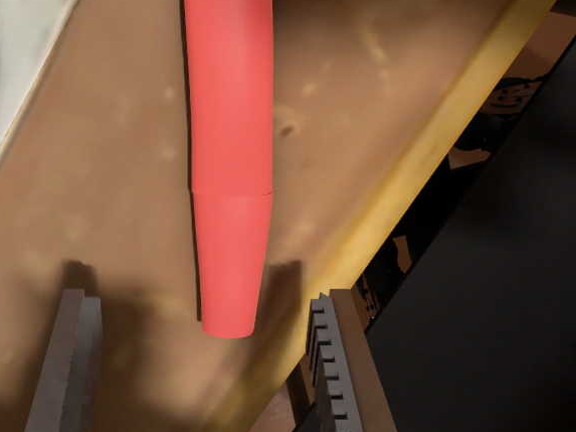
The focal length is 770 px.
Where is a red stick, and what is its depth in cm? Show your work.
Pixel: (232, 116)
Edges: (190, 84), (273, 80)
Size in pixels = √((273 − 190)² + (84 − 80)²) = 83 px
True size ≈ 1.6 cm
Depth = focal length × true size ÷ size in pixels = 770 × 1.6 ÷ 83 = 14.8 cm
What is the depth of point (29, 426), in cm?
11.5
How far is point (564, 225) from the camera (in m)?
0.669
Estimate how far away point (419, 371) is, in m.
0.716
